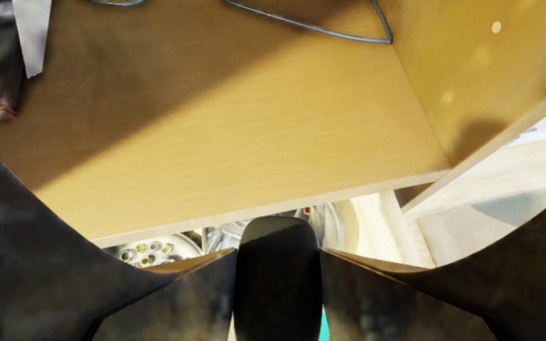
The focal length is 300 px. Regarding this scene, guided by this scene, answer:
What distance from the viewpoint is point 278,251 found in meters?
0.112

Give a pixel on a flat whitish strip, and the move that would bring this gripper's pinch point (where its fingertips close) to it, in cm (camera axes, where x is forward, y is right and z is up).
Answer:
(29, 12), offset (11.3, -19.1, 15.8)

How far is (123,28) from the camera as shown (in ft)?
0.779

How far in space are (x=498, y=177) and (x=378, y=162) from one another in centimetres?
149.3

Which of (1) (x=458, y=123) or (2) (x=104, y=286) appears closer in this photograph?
(2) (x=104, y=286)

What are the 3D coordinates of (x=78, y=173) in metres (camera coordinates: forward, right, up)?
(0.188, -0.123, -0.002)

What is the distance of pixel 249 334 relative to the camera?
9.7cm

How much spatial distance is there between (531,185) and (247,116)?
161.6 cm

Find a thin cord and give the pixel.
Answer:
[275, 15]

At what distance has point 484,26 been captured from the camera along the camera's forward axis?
5.53 inches

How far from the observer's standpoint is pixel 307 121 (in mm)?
199

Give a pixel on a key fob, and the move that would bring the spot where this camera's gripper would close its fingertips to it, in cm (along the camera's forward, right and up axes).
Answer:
[265,313], offset (-1.9, -0.4, -1.4)

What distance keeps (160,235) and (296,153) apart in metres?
0.101

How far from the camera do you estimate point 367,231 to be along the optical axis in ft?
0.935

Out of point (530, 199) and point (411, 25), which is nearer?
point (411, 25)

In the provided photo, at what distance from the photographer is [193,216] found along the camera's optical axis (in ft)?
0.575

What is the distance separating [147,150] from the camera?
19.3 cm

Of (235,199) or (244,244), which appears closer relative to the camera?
(244,244)

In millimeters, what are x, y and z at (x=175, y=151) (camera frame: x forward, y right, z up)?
(192, -63, 12)

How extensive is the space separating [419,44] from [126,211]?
0.690ft
